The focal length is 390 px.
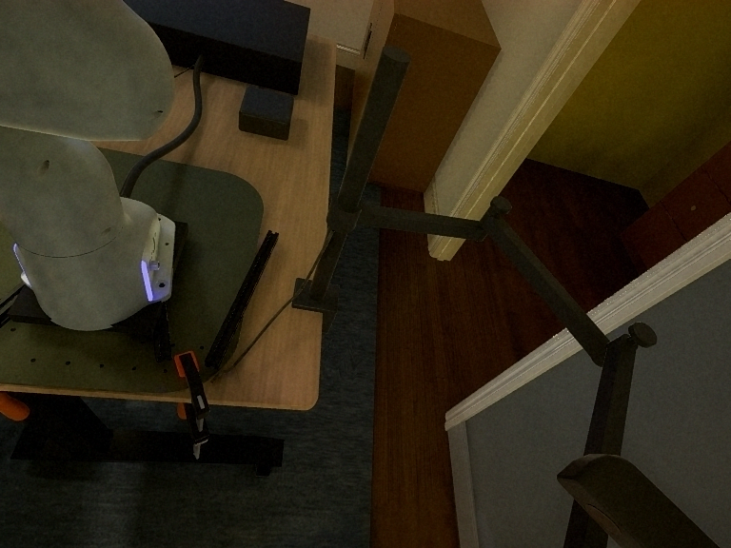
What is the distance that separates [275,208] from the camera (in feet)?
2.592

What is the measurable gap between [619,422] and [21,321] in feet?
2.348

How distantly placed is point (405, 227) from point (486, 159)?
1119 mm

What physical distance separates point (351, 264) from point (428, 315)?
411 millimetres

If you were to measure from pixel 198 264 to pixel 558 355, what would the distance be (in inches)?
32.59

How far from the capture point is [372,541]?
1156mm

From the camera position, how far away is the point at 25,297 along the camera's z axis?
1.698 ft

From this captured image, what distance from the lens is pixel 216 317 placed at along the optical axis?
613 millimetres

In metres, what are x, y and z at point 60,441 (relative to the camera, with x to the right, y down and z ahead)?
(-0.702, 0.387, 0.896)

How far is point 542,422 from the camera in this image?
97.0 centimetres

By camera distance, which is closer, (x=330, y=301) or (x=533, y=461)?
(x=330, y=301)

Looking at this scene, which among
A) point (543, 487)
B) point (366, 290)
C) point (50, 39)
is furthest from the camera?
point (366, 290)

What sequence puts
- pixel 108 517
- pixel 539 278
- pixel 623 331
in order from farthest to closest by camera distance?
1. pixel 108 517
2. pixel 623 331
3. pixel 539 278

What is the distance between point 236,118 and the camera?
0.924 metres

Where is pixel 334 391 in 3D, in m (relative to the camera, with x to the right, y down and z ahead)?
(-0.110, 0.418, 1.385)

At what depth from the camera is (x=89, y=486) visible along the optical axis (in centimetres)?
104.4

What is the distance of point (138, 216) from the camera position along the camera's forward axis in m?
0.540

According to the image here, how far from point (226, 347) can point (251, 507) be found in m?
0.794

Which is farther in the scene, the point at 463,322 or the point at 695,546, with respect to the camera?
the point at 463,322

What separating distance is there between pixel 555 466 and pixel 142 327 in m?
0.911

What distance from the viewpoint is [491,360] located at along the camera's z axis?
65.48 inches

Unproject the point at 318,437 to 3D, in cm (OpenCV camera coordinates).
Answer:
(-15.5, 53.6, 128.0)

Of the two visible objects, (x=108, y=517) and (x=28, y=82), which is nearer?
(x=28, y=82)
